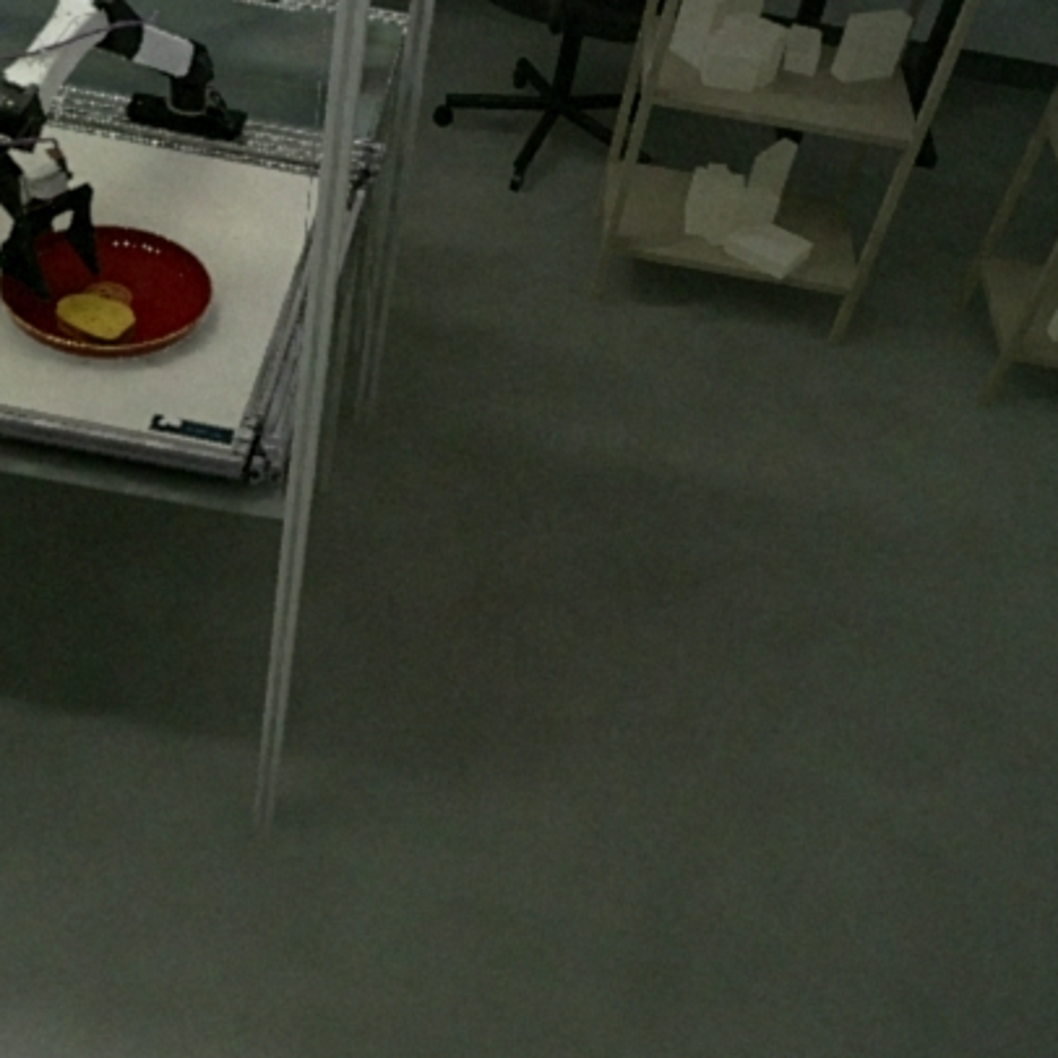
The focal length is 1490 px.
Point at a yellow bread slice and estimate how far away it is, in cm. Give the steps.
Position in the image: (108, 316)
Opposite edges: (57, 319), (134, 319)
Apparent span = 134 - 57 = 77 px
Real span ≈ 10.6 cm
Depth = focal length · real span / apparent span = 1490 · 10.6 / 77 = 205.1 cm
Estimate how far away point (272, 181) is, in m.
2.43
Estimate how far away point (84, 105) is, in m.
2.53
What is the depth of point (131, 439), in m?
1.96
